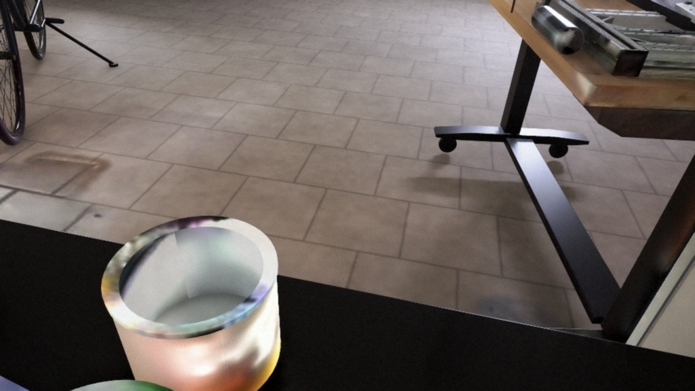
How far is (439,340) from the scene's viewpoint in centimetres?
26.6

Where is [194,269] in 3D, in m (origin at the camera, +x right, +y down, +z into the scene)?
(-0.090, 0.044, 0.269)

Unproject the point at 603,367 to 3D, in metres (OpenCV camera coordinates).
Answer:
(0.142, 0.096, 0.256)

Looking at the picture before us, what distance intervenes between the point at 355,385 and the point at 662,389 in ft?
0.541

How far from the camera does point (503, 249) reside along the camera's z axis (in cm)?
145.7

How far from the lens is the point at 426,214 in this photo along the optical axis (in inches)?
62.50

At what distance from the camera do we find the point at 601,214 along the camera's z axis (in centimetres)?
163.2

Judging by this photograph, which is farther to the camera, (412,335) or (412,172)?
(412,172)

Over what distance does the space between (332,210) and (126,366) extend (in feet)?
4.413

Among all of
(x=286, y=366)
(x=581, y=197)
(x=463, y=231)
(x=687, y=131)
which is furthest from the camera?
(x=581, y=197)

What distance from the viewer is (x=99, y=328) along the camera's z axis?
26.2 centimetres

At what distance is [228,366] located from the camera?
0.210 meters

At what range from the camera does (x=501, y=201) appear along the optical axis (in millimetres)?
1674

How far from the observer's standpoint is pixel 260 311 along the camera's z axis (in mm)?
210

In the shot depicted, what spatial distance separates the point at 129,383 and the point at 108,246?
135 millimetres

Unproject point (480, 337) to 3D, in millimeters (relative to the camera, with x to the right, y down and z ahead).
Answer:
(78, 83, 269)

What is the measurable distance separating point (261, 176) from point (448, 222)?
0.709 m

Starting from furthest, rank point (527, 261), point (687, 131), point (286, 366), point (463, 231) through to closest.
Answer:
point (463, 231), point (527, 261), point (687, 131), point (286, 366)

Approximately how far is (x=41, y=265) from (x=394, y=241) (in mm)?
1219

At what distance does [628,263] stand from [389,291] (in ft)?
2.529

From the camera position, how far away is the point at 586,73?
675mm

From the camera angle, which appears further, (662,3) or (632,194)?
(632,194)

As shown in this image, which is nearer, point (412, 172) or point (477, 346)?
point (477, 346)
